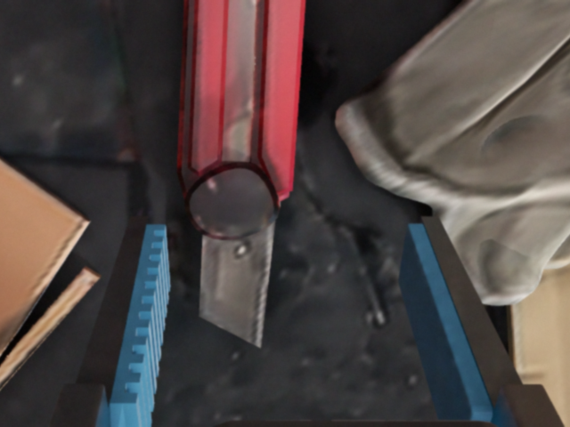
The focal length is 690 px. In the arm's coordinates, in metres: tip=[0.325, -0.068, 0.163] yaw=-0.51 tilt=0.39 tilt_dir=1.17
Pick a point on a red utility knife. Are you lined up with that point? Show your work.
Red utility knife: at (241, 150)
Going straight down, the gripper lands at: (281, 197)
Error right in the picture ~ -0.012 m
Error up in the picture ~ 0.015 m
Picture right, in the arm's axes = (cos(yaw), sin(yaw)) = (cos(-0.51), sin(-0.51)) = (0.873, -0.488)
Picture up, in the arm's axes = (-sin(yaw), cos(yaw)) = (0.488, 0.873)
Move = error right * picture right + error up * picture up = -0.012 * (0.873, -0.488) + 0.015 * (0.488, 0.873) = (-0.003, 0.019) m
Goal = tip + move = (0.325, -0.068) + (-0.003, 0.019) = (0.322, -0.049) m
Length of the move = sqrt((-0.003)**2 + 0.019**2) = 0.019 m
Lined up (within 0.02 m)? 0.019 < 0.02, so yes
